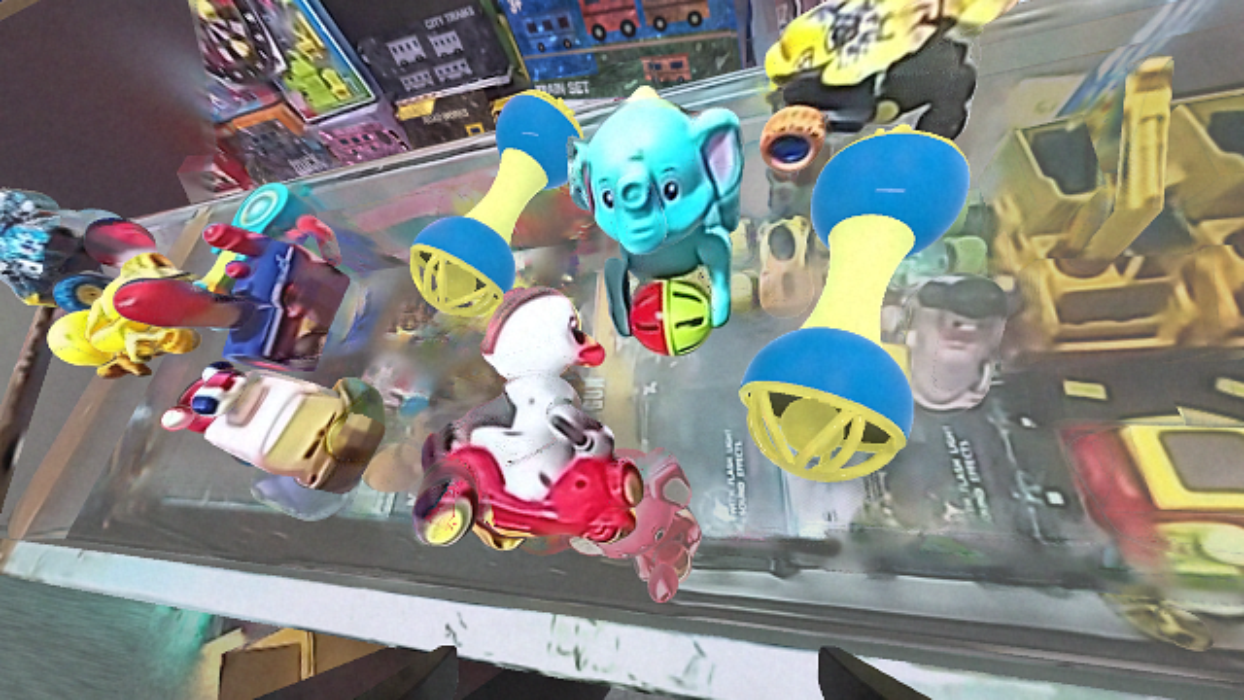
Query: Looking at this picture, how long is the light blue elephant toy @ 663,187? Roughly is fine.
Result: 11 cm
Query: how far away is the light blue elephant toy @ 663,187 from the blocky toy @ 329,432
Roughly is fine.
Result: 23 cm
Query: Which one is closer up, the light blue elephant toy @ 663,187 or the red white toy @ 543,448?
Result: the light blue elephant toy
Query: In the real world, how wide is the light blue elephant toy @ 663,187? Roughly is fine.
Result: 5 cm
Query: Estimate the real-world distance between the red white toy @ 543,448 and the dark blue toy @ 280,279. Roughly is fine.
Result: 24 cm
